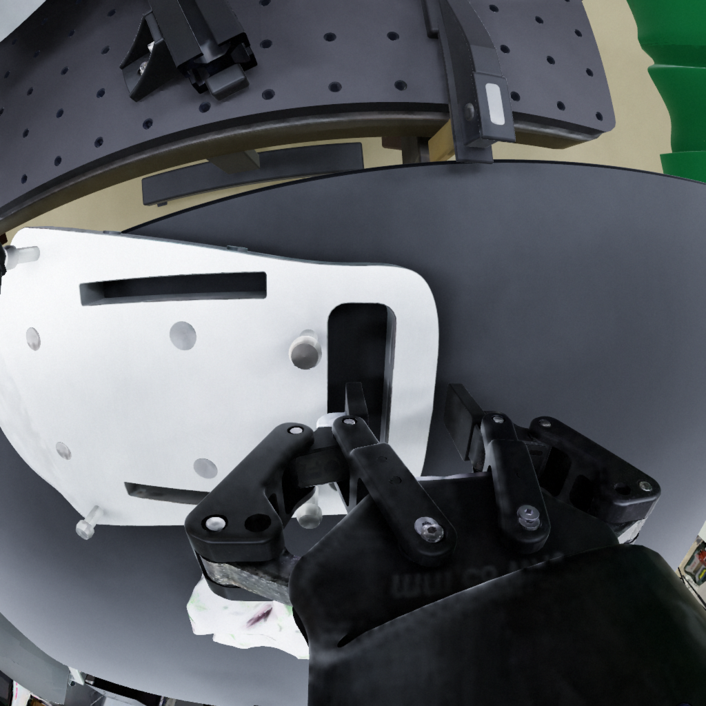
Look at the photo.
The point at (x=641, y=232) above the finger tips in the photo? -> Yes.
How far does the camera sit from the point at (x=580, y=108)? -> I'd say 129 mm.
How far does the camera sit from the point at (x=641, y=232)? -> I'd say 157 mm.
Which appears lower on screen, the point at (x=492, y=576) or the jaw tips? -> The point at (x=492, y=576) is lower in the picture.
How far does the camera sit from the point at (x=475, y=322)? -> I'd say 168 mm.
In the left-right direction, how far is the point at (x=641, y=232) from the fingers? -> About 159 mm to the right.
